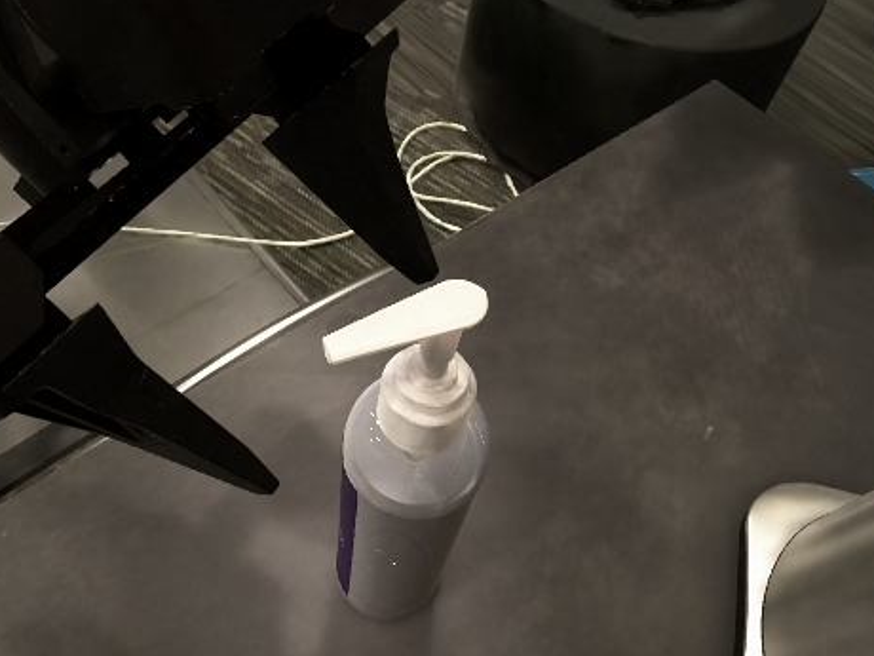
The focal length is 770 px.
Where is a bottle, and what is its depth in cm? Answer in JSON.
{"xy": [424, 520], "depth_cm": 24.0}
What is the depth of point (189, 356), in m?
1.399
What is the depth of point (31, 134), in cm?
18.4
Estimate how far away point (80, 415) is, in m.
0.201
